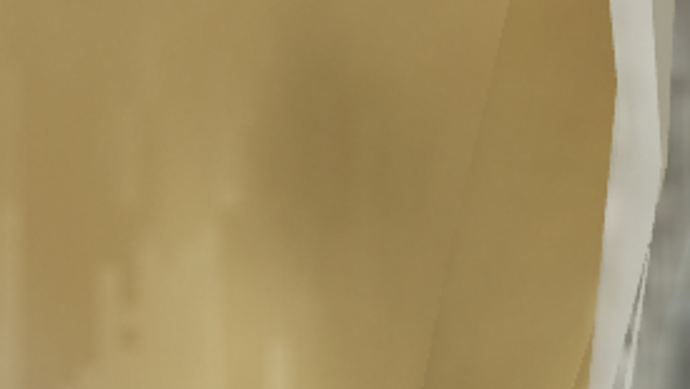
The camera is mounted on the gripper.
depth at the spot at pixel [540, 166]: 18.3 in
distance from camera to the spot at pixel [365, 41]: 18.8 in
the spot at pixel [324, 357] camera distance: 16.8 in
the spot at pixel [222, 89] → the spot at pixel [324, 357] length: 2.7 in
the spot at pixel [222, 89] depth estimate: 16.0 in
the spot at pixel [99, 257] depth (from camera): 13.2 in
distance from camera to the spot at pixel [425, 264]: 17.9 in
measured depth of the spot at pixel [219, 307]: 15.6 in
